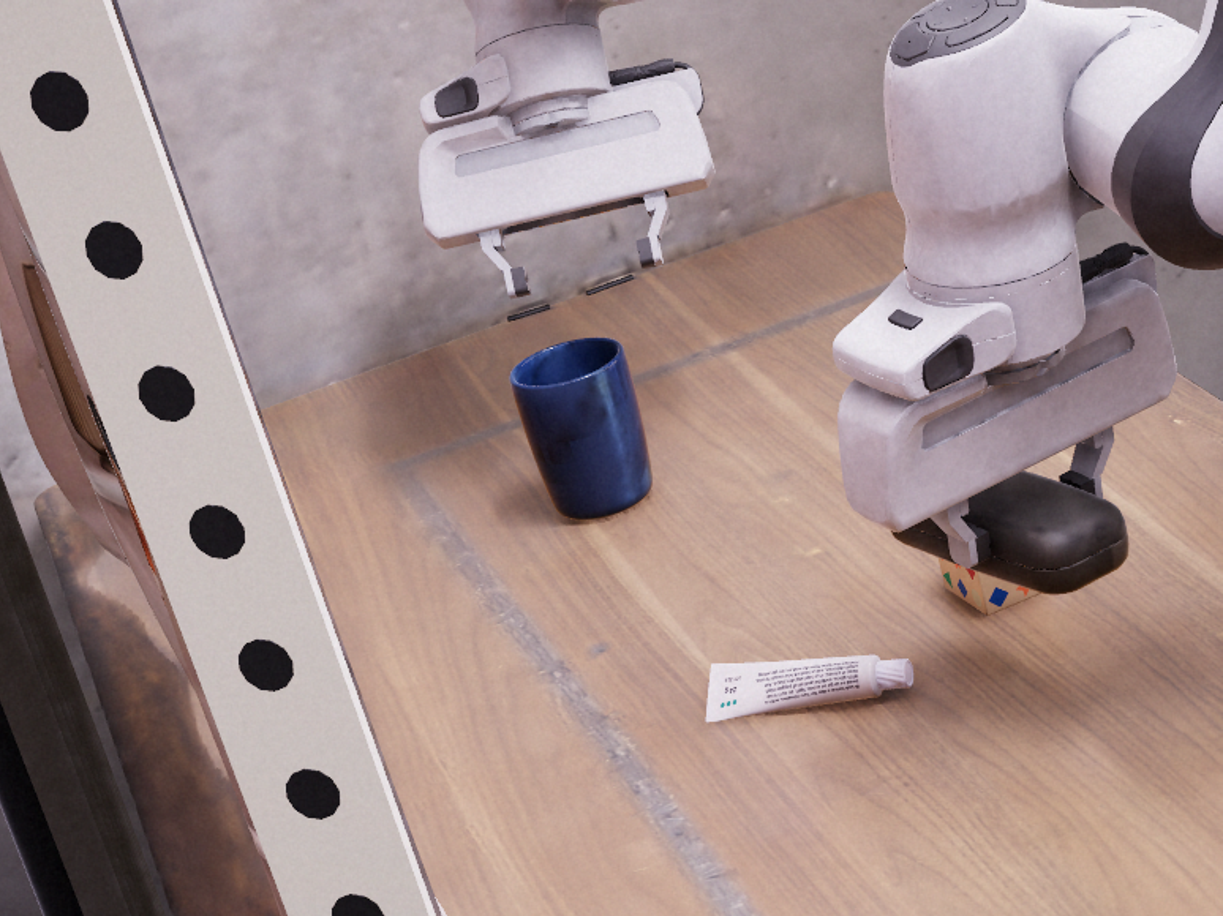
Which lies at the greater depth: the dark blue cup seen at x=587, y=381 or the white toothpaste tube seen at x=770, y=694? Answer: The dark blue cup
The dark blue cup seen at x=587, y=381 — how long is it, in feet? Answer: Roughly 0.4 ft
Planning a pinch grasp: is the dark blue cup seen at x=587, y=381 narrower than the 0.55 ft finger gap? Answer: Yep
